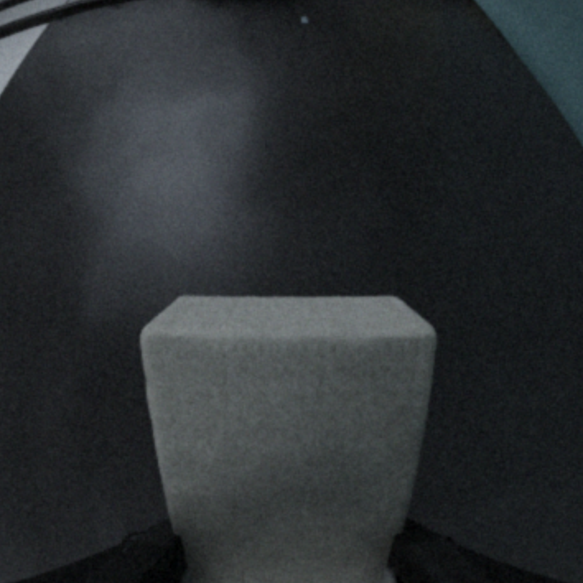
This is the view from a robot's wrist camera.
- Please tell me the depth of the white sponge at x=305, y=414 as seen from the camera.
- It's roughly 7.2 cm from the lens.
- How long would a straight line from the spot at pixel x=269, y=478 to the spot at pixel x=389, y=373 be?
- The distance is about 3.4 cm.
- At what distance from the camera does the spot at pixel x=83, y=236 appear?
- I'd say 27.4 cm.
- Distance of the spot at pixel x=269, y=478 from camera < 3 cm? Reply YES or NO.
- NO
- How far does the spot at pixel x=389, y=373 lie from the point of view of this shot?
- It's 7.1 cm away.
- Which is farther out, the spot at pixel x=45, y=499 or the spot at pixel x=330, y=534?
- The spot at pixel x=45, y=499 is further.
